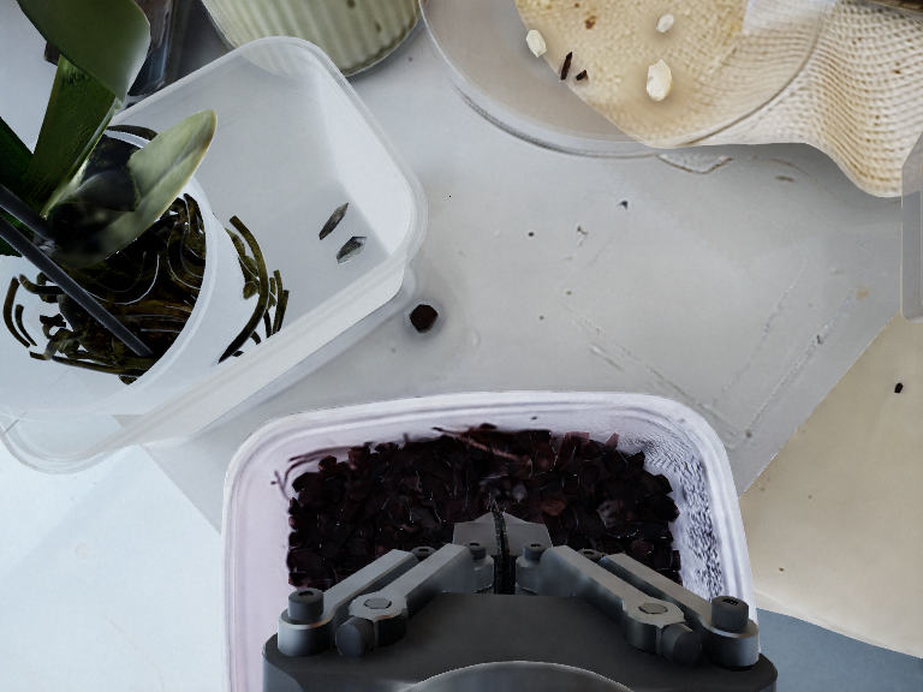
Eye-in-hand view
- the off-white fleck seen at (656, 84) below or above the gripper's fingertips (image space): above
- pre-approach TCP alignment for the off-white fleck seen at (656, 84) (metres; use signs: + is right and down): [0.088, -0.195]
